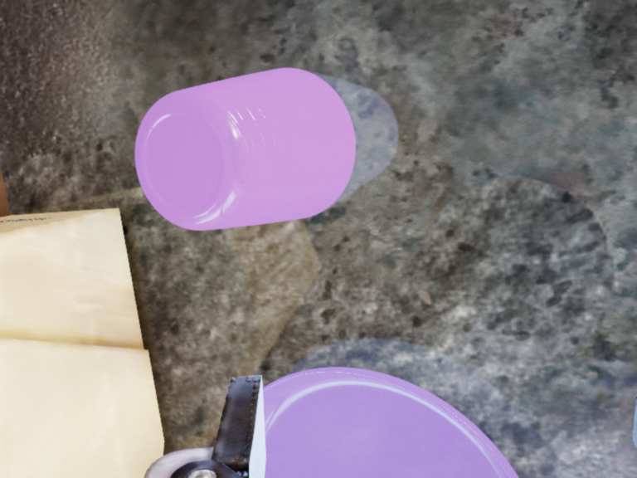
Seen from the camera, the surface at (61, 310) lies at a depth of 0.362 metres.
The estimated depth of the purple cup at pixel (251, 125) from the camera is 0.267 metres.
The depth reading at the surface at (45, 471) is 0.346 metres.
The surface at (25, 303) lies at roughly 0.343 metres from the camera.
